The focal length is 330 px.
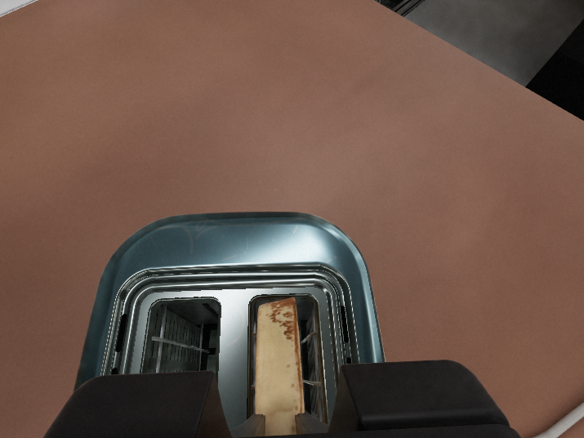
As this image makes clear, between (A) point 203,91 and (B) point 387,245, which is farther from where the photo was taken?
(A) point 203,91

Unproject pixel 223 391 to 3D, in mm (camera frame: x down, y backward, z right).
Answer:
(83, -158, -33)

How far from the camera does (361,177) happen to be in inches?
16.62

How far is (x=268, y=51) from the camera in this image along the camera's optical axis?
51.5 cm

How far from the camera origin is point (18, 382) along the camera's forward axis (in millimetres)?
308

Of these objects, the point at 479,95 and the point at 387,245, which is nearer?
the point at 387,245

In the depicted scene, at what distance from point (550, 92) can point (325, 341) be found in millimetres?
1597

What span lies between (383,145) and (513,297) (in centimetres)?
23.6

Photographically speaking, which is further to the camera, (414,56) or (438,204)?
(414,56)

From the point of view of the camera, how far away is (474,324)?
351 mm

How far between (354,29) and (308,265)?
50.6cm

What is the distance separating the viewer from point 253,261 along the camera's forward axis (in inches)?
7.26

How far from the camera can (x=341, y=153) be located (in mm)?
437

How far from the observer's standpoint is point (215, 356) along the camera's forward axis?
27.6 cm

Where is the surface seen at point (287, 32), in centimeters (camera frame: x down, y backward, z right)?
(-30.7, -53.6, -0.7)

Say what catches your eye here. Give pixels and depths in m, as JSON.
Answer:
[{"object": "toaster cord", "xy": [550, 437], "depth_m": 0.303}, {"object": "bread slice", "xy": [278, 329], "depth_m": 0.147}]

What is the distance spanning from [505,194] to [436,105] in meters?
0.161

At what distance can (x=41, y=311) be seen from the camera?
1.102 feet
